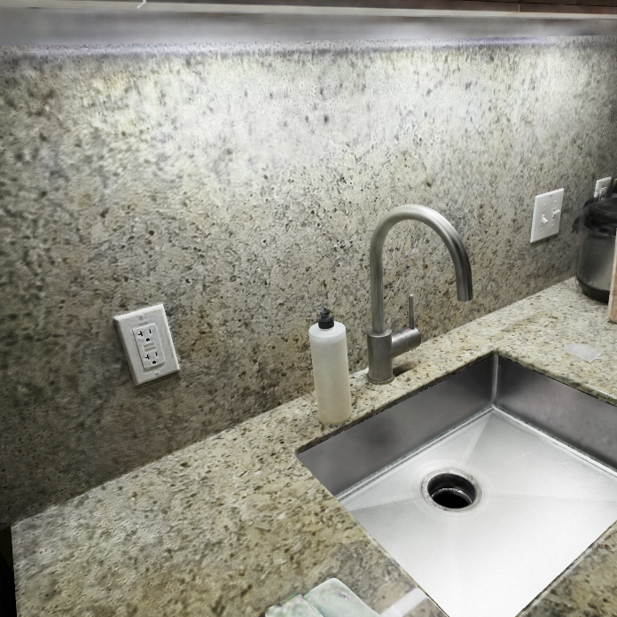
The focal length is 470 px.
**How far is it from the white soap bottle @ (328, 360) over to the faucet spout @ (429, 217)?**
Around 27.3 centimeters.

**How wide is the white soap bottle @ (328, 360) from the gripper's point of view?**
Around 5.9 centimeters.

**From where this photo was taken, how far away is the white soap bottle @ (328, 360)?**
Around 76.6 centimeters.

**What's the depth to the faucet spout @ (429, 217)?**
Around 69.8 centimeters.

